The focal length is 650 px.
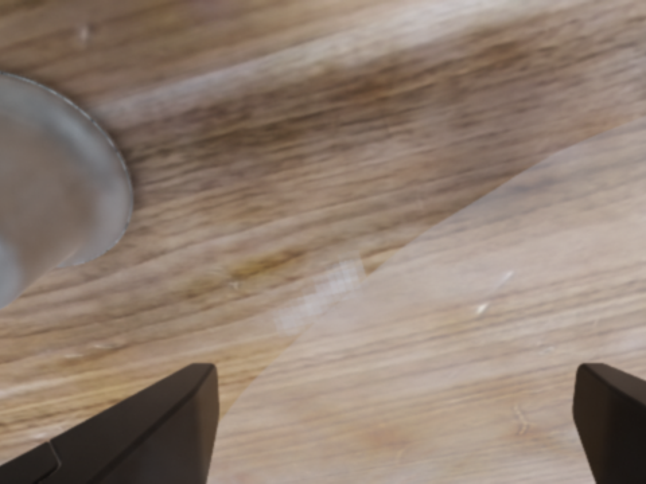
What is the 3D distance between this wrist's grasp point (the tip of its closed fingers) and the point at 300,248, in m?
0.127

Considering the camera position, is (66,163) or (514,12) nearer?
(514,12)

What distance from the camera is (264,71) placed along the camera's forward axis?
0.195 meters

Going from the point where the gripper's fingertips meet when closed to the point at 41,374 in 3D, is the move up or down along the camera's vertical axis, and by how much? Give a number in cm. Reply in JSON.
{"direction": "down", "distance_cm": 3.1}

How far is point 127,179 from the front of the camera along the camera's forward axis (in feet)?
0.718

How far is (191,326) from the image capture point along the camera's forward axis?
26.2 cm

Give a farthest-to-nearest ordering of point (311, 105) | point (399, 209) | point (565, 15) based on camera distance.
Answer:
point (399, 209)
point (311, 105)
point (565, 15)

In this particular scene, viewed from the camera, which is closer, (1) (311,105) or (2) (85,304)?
(1) (311,105)

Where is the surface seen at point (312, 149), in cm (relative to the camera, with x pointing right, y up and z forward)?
(-0.3, 3.0, 21.0)

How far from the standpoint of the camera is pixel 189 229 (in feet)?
0.764

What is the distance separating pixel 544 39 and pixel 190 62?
0.338 feet

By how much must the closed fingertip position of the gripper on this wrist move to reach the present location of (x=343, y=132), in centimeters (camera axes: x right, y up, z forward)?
(-0.6, 6.0, 9.4)

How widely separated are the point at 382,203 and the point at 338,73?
0.158 feet

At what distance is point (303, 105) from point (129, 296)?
0.107 meters

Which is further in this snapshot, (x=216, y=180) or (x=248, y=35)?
(x=216, y=180)

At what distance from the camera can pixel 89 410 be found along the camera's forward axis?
0.299 meters

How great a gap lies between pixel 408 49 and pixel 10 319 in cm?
19.0

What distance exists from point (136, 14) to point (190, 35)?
0.016 metres

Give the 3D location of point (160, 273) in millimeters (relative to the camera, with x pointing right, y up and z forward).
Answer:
(-60, -12, 246)

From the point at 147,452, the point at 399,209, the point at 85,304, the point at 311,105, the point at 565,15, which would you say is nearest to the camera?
the point at 147,452

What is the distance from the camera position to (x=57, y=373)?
0.285 meters

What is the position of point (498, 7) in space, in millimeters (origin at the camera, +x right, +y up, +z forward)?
(49, 65, 178)

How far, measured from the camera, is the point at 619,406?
91 millimetres

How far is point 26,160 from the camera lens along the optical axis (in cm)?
19.4

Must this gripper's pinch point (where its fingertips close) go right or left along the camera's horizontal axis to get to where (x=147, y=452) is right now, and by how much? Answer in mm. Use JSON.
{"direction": "left", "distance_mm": 33}

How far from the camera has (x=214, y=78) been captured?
0.198 m
